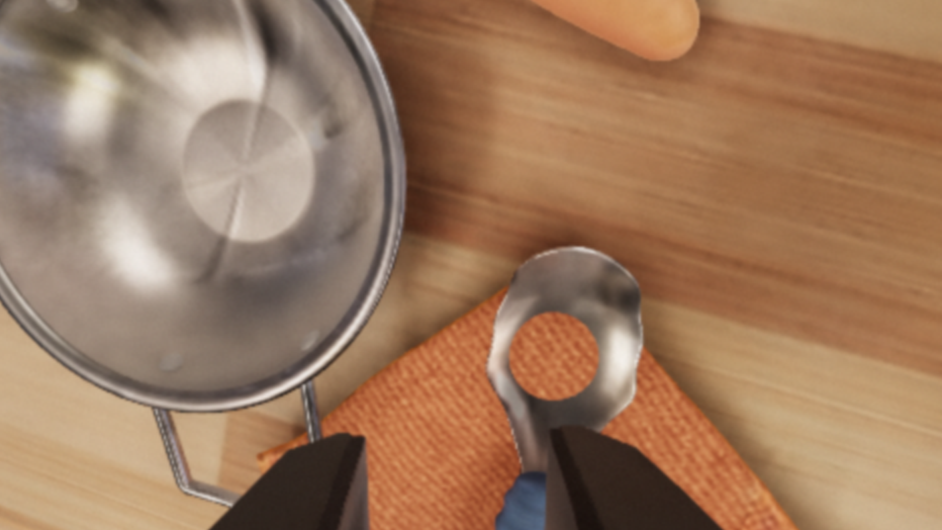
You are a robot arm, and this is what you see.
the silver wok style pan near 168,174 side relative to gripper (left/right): left
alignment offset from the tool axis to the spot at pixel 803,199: 0.072 m right, 0.042 m up
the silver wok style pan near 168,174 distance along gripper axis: 0.056 m
